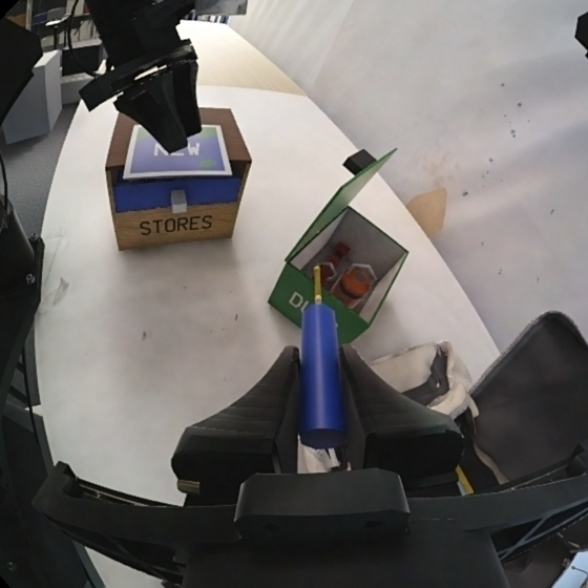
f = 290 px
Relative to the camera, the orange cylinder at [347, 289] sits at a depth of 39.3 centimetres.
The arm's lateral step to align the jaws with the dark red stick is 4.2 centimetres right.
Relative to the gripper, the orange cylinder at [347, 289] is on the right.
